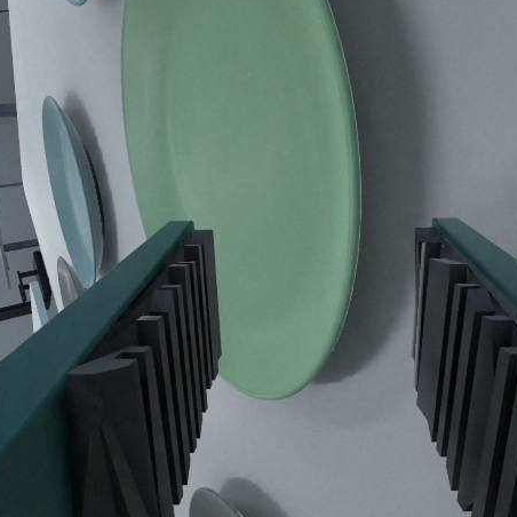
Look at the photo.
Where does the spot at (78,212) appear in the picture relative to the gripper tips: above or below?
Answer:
above
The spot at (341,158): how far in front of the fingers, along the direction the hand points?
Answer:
approx. 4.9 centimetres
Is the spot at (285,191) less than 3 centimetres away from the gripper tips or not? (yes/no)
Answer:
no
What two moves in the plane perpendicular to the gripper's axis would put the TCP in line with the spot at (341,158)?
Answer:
0.8 centimetres right, then 1.5 centimetres up
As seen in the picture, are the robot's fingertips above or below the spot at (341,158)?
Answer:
below
